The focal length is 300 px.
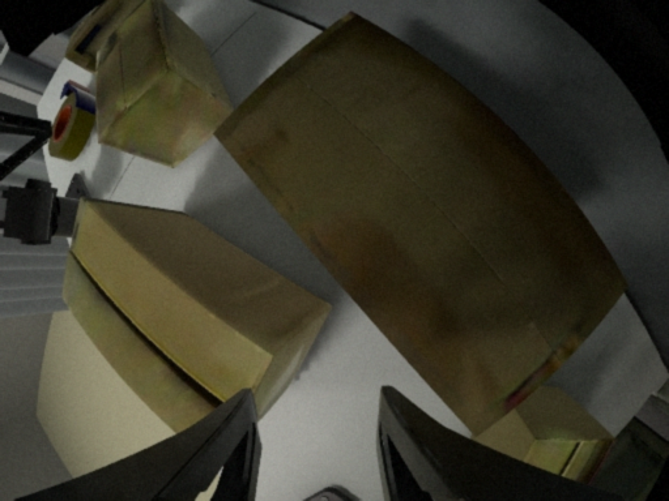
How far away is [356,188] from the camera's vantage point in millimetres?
124

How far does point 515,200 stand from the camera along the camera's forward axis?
4.23 inches

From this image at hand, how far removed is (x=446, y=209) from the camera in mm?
115

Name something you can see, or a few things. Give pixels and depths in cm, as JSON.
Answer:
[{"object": "cardboard box", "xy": [190, 305], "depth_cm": 15.0}]

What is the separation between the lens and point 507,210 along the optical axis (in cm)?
10.8

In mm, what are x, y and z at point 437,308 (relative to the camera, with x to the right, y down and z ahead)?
(42, 24, 114)

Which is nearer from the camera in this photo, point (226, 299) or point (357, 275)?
point (357, 275)

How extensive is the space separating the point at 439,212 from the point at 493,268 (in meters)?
0.03

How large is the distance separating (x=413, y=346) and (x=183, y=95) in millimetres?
272

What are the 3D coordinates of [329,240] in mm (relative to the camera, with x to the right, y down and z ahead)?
(-2, -4, 126)

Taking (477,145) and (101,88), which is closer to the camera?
(477,145)

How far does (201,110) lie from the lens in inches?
9.95

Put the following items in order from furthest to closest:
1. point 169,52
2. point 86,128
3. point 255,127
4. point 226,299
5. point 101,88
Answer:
1. point 86,128
2. point 101,88
3. point 169,52
4. point 226,299
5. point 255,127

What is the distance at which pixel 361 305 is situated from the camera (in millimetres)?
122

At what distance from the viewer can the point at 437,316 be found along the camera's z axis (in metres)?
0.11

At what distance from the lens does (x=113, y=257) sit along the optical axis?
167 millimetres

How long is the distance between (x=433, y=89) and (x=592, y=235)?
3.92 inches

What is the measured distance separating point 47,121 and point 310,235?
0.24m
